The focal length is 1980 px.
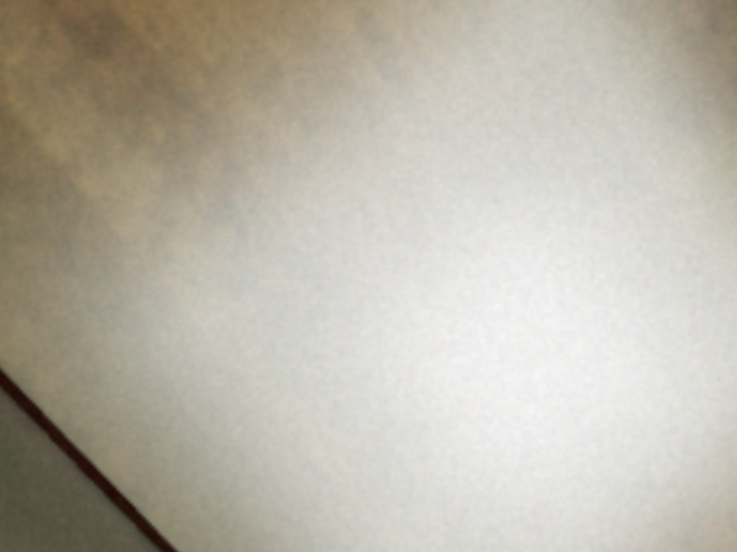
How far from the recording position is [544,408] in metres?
0.491

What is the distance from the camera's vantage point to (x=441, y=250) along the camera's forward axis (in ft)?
1.526

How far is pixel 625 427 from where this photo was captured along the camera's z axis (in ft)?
1.654

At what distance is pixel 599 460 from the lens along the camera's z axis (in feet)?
1.652

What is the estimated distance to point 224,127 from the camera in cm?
43.2

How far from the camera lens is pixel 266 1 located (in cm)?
42.8

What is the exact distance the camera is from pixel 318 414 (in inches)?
18.26

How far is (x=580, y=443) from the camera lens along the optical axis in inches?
19.66
